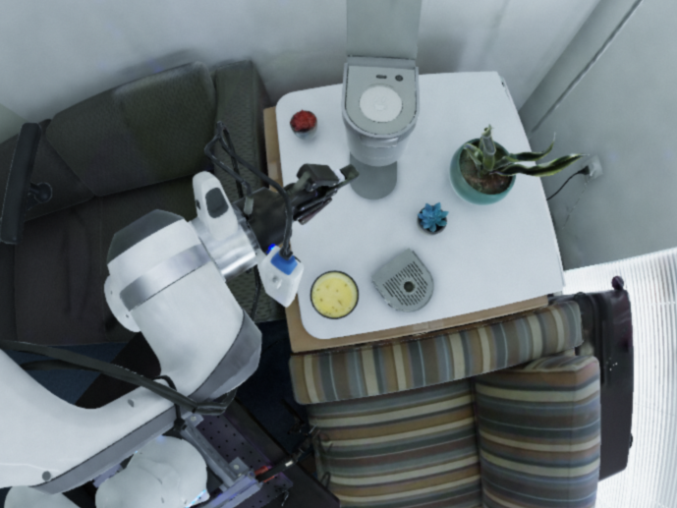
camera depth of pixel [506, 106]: 0.775 m
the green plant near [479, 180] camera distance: 0.655 m
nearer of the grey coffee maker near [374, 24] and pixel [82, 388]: the grey coffee maker near [374, 24]
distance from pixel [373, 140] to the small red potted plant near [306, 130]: 0.321 m
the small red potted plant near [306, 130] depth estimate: 0.737 m
